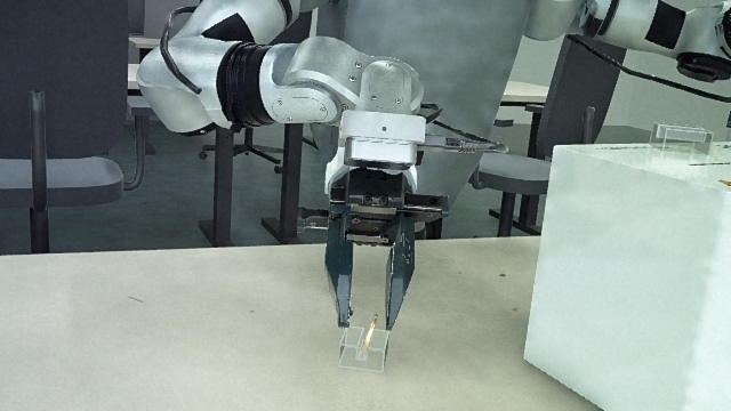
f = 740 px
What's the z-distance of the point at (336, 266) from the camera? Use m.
0.462
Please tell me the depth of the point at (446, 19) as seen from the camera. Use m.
0.727
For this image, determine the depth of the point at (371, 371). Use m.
0.452
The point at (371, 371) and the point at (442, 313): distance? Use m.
0.115
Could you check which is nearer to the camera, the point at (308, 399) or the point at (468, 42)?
point at (308, 399)
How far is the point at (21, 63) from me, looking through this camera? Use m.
1.903
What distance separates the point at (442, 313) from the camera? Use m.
0.551
